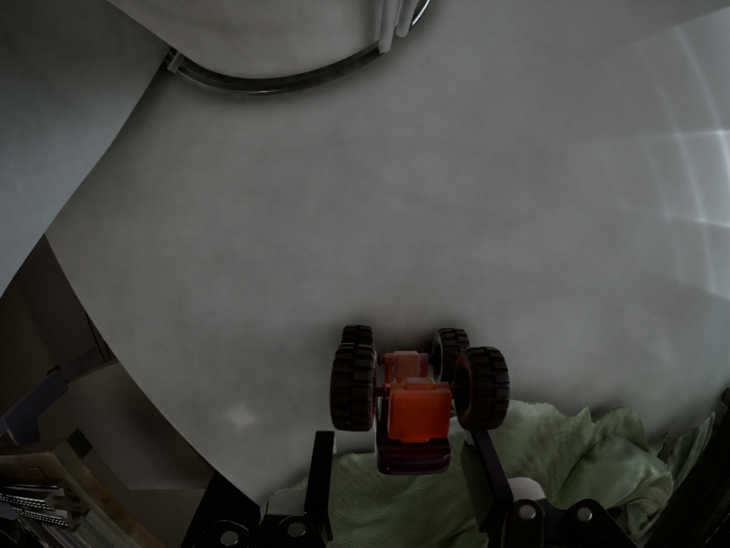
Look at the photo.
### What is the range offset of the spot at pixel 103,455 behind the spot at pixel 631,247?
0.669 meters

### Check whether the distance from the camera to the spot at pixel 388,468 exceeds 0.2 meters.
no

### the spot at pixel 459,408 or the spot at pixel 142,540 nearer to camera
the spot at pixel 459,408

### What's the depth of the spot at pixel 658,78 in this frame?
0.114 meters

